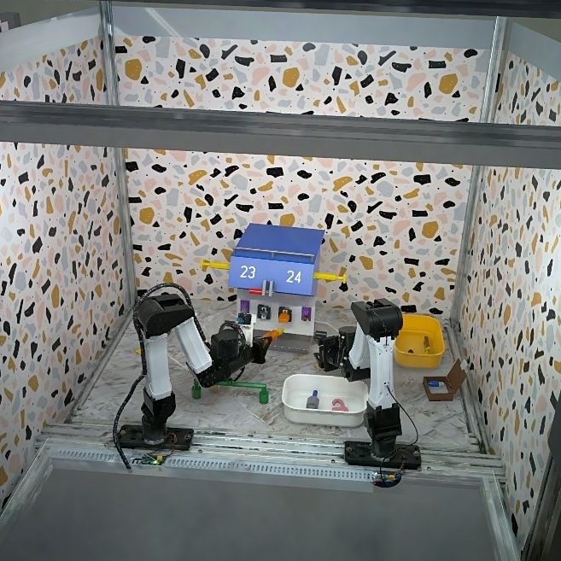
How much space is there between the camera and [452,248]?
2352mm

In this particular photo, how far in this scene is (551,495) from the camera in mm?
1429

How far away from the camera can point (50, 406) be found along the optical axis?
6.313 feet

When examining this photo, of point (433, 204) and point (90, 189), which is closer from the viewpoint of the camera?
point (90, 189)

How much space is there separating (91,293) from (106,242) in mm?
194

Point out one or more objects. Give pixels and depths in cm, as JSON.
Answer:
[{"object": "blue sloped-roof box", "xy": [259, 265], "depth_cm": 200.0}]

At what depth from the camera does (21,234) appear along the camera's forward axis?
5.607 ft

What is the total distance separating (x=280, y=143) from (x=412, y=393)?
1149 millimetres

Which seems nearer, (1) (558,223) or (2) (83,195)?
(1) (558,223)

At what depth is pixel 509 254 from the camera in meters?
1.914

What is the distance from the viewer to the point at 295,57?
6.913 ft

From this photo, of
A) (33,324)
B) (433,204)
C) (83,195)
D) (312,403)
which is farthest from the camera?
(433,204)

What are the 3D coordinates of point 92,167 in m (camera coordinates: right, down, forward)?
(-0.592, -0.356, 2.132)

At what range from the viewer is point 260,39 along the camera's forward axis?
82.28 inches

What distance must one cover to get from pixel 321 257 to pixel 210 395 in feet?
2.253

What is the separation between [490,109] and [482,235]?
0.402 meters

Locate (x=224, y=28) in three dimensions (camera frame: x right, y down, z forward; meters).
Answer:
(-0.173, -0.784, 2.081)

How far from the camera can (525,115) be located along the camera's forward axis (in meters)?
1.855
